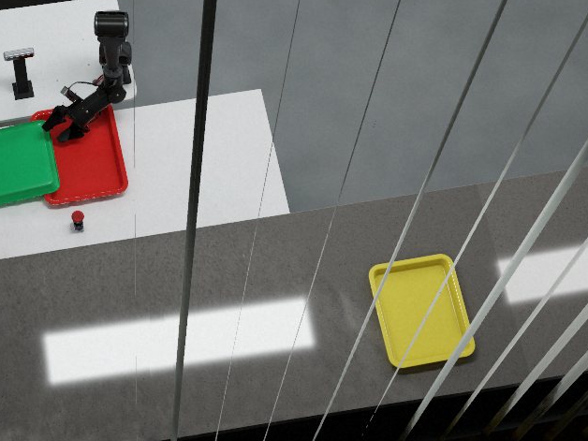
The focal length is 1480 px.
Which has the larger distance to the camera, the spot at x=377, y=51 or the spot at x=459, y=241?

The spot at x=377, y=51

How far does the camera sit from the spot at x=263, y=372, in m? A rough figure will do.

Roughly 4.2 m

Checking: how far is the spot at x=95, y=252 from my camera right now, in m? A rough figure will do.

Roughly 4.3 m

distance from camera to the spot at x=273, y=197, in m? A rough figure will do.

Roughly 4.5 m

